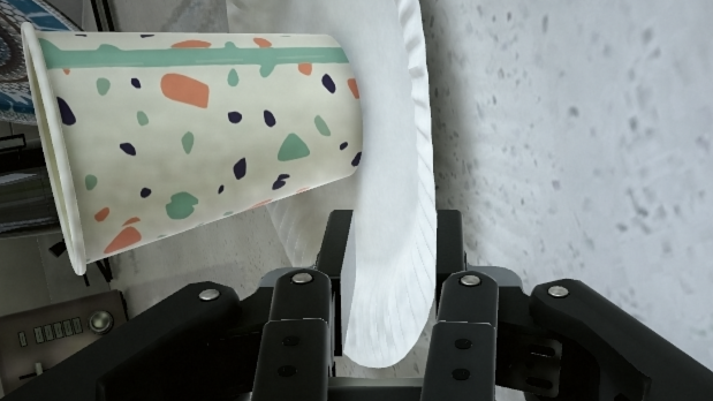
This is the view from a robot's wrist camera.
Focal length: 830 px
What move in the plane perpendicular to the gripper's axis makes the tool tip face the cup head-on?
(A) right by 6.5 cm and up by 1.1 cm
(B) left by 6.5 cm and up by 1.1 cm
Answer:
(B)
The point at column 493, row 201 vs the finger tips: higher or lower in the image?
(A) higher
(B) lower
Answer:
(A)
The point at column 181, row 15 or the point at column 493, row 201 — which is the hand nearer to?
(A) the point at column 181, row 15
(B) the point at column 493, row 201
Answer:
(B)
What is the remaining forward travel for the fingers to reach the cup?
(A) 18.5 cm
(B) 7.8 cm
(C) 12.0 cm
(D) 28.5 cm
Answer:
(B)
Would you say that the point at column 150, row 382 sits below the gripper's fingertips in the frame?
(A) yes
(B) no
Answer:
(A)
